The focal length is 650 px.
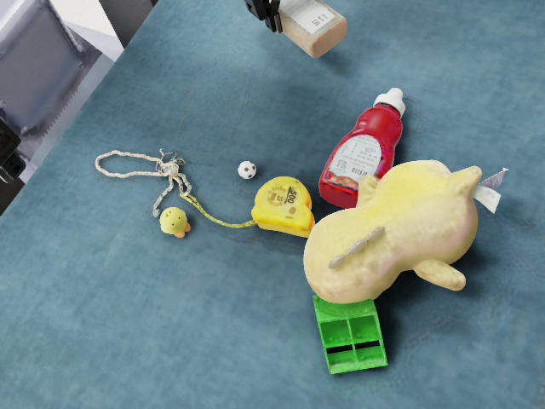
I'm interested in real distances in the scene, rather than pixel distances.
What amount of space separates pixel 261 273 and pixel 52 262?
27.7 cm

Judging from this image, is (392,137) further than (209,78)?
No

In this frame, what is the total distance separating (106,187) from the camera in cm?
88.5

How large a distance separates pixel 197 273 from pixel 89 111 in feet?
1.038

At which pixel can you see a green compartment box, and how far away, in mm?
(363,327), 721 mm

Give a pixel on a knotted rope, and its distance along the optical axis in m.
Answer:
(169,164), 0.866 m

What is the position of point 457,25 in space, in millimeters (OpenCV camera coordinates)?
(262, -253, 921)

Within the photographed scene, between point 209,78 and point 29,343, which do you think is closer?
point 29,343

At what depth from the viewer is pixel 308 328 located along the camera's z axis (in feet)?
2.464

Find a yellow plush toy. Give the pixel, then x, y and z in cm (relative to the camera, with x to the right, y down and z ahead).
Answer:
[415, 204], at (15.1, 0.0, 68.9)

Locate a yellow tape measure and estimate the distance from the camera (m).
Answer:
(295, 207), 0.784 m

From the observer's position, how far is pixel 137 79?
3.165 ft

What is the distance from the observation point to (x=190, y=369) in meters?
0.750

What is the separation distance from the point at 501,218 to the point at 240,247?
317 millimetres

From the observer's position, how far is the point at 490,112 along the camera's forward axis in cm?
84.7

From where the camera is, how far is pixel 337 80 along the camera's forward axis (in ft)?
2.979

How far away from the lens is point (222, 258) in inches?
31.83

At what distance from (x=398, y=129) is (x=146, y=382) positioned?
0.429m

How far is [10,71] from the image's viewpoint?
1.044 metres

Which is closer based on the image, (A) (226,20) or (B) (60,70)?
(A) (226,20)

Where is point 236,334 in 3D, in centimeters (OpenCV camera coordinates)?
(-4.2, 15.2, 76.1)

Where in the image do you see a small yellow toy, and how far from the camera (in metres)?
(170, 220), 0.809 metres
